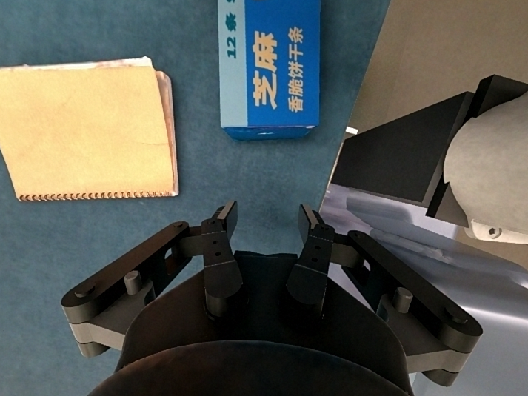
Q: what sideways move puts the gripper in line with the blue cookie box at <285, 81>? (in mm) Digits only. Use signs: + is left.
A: -15
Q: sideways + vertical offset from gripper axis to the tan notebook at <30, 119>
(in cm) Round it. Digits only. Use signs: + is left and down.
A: +28, -8
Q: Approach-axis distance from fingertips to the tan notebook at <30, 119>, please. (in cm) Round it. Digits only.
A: 6
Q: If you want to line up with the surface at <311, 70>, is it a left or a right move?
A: right
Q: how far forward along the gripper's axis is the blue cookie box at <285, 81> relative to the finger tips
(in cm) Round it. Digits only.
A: 5
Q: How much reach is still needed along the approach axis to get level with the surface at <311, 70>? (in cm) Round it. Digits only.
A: 5
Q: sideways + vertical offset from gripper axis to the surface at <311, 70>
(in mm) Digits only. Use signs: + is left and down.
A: -39, -123
